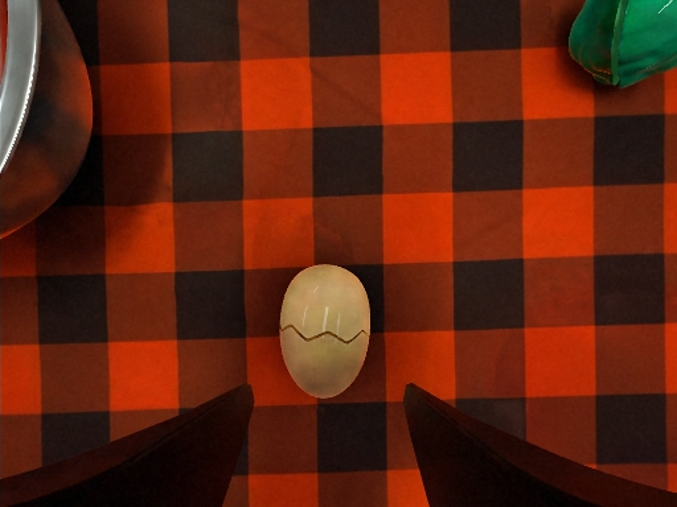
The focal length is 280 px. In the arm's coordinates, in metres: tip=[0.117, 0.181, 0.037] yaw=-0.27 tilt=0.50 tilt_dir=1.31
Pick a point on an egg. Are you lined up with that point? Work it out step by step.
Egg: pixel (336, 371)
Going straight down, the gripper lands at: (329, 380)
Error right in the picture ≈ 0.004 m
Error up in the picture ≈ 0.004 m
Picture right, in the arm's axes = (cos(yaw), sin(yaw)) = (cos(-0.27), sin(-0.27)) = (0.964, -0.267)
Picture up, in the arm's axes = (-sin(yaw), cos(yaw)) = (0.267, 0.964)
Move = error right · picture right + error up · picture up = 0.004 · (0.964, -0.267) + 0.004 · (0.267, 0.964) = (0.005, 0.003) m
Target = tip + move = (0.117, 0.181) + (0.005, 0.003) = (0.122, 0.184) m
Length of the move = √(0.005² + 0.003²) = 0.006 m
Lined up (within 0.02 m)? 0.006 < 0.02, so yes
